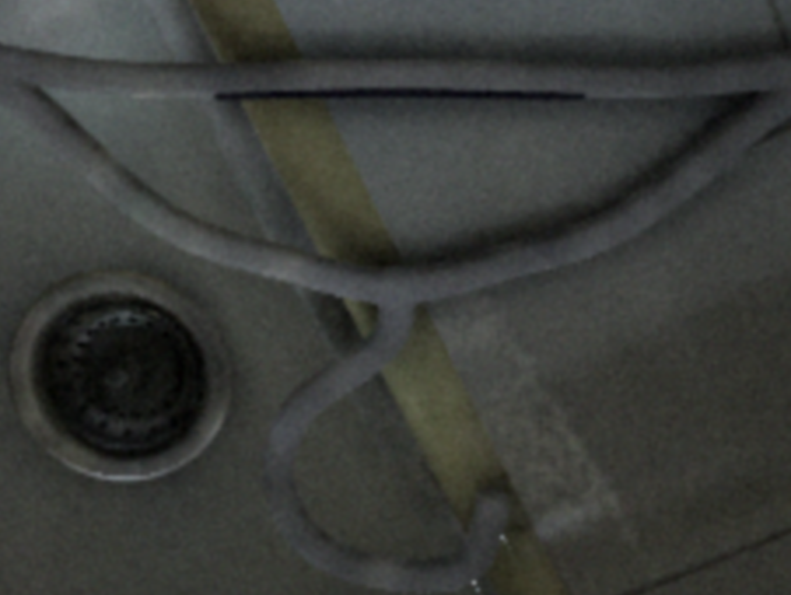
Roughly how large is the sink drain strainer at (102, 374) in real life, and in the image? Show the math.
Real size ≈ 8.0 cm
Endpoints: (42, 374), (199, 374)
Size in the image = 199 − 42 = 157 px
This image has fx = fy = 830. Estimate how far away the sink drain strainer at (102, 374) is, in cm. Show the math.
Depth = focal length × real size ÷ size in the image = 830 × 8.0 ÷ 157 = 42.3 cm
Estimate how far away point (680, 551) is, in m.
0.24
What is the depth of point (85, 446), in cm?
43.0
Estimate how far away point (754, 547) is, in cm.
23.7
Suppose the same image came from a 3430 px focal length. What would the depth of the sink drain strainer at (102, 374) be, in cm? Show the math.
Depth = focal length × real size ÷ size in the image = 3430 × 8.0 ÷ 157 = 174.8 cm
